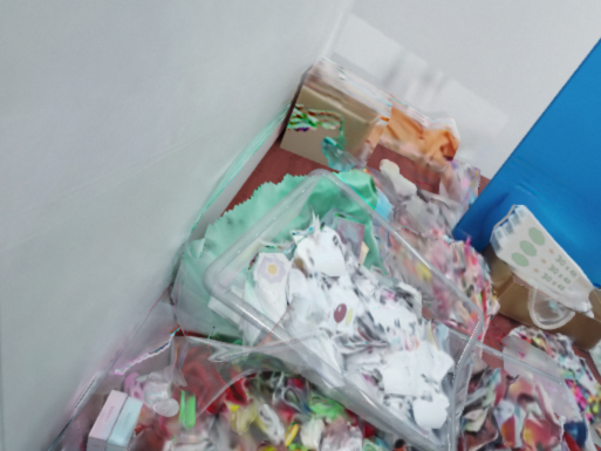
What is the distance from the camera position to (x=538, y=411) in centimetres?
71.1

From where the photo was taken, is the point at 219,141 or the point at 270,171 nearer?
the point at 219,141

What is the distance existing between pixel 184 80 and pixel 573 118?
1.18 metres

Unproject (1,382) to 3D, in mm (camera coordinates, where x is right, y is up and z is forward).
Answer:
(-244, -129, 347)

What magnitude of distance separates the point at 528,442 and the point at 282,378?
42.3cm

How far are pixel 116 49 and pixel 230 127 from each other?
1.428ft

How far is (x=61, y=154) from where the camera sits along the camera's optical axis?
0.931ft

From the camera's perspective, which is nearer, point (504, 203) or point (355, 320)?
point (355, 320)

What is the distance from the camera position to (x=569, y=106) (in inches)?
45.03

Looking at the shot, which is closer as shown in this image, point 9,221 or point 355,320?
point 9,221

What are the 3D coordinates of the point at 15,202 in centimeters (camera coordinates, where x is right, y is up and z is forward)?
(-17.2, 1.4, 26.1)

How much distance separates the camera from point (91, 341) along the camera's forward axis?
0.53m

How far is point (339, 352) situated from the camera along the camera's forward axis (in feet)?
2.12

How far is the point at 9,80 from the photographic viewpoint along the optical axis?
0.704 ft

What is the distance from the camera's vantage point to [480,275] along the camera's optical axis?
116.4 cm

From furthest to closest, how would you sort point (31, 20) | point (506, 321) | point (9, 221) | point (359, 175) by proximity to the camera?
point (506, 321) → point (359, 175) → point (9, 221) → point (31, 20)

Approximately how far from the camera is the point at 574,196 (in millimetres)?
1271

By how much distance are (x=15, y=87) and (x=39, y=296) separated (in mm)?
189

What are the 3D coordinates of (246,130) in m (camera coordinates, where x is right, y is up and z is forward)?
(-0.112, 0.200, 0.886)

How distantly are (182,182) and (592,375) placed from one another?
1.29 metres

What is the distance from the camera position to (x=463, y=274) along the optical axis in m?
1.10

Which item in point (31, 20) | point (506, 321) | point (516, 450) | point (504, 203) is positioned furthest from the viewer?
point (504, 203)

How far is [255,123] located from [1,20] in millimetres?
777
